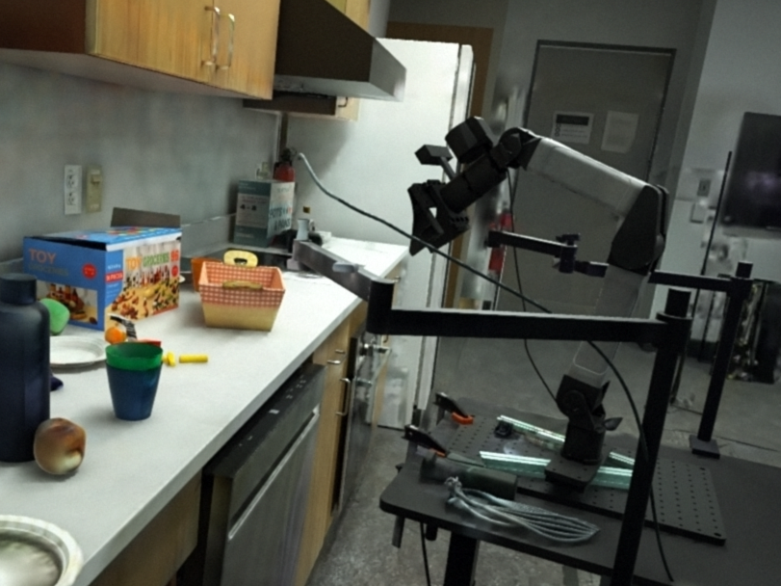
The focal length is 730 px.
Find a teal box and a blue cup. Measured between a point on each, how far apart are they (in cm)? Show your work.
Teal box: pixel (271, 219), depth ≈ 272.7 cm
Blue cup: pixel (135, 392), depth ≈ 100.8 cm
Difference across the image ≈ 51.2 cm
Depth difference = 272.7 - 100.8 = 171.9 cm
Straight-line distance = sqrt(difference across the image^2 + depth difference^2) = sqrt(51.2^2 + 171.9^2) = 179.4 cm
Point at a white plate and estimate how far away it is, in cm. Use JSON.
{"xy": [1, 545], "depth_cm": 70.0}
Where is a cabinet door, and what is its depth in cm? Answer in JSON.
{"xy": [172, 30], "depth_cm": 132.5}
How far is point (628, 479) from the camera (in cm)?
123.8
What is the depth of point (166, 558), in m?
0.947
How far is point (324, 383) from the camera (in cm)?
158.8
